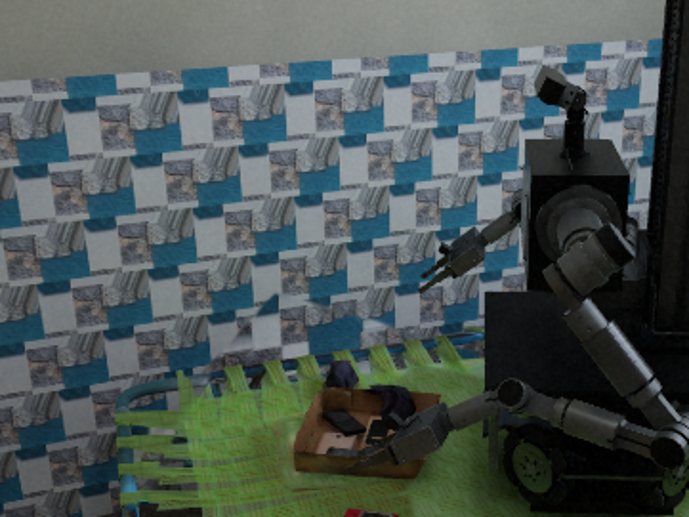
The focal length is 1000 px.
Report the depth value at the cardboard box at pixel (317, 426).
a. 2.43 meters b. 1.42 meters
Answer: a
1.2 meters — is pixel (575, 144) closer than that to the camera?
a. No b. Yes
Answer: a
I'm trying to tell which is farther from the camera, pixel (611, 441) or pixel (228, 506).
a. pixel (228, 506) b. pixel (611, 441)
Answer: a
